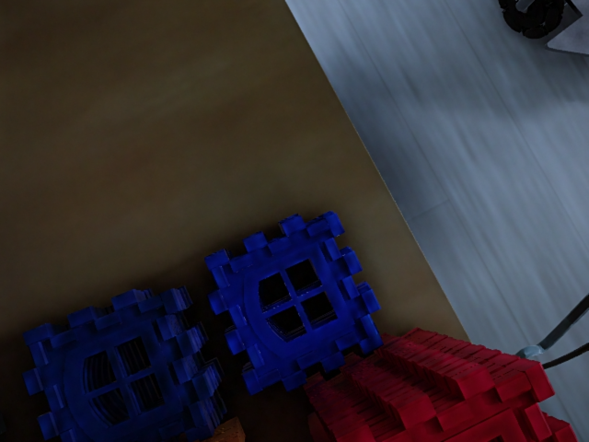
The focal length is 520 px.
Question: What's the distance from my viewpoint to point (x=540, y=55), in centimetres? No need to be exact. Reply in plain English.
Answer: The z-distance from the camera to point (x=540, y=55) is 106 centimeters.

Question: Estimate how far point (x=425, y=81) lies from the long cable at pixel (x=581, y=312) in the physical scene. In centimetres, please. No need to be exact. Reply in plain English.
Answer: The long cable at pixel (x=581, y=312) and point (x=425, y=81) are 84 centimeters apart.

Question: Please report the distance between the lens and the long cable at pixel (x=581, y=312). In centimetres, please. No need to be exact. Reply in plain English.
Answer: From the viewpoint of this photo, the long cable at pixel (x=581, y=312) is 27 centimeters away.

